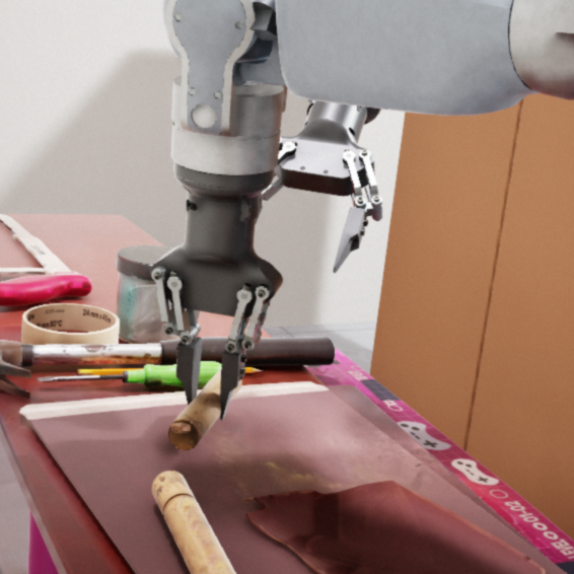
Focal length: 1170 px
closest to cam between the green screwdriver at (x=164, y=378) and the red handled hacksaw at (x=53, y=285)?
The green screwdriver.
does the spot at (x=572, y=371) exceed 1000 mm in distance from the camera
Write 1 for yes and 0 for no.
1
How far away does the thin flat sheet at (x=397, y=553) sit from the point where this was shot?
Roughly 750 mm.
Between the spot at (x=144, y=241) and the light wooden dowel at (x=176, y=502), what's closest to the camera?
The light wooden dowel at (x=176, y=502).
Is the spot at (x=217, y=544) or the spot at (x=268, y=299) the nearer one?
The spot at (x=217, y=544).
Give me the range from the camera to the spot at (x=155, y=349).
Roughly 1039 mm.
how far is the red handled hacksaw at (x=53, y=285) from the thin flat sheet at (x=397, y=553) in real life
Roughly 559 mm.
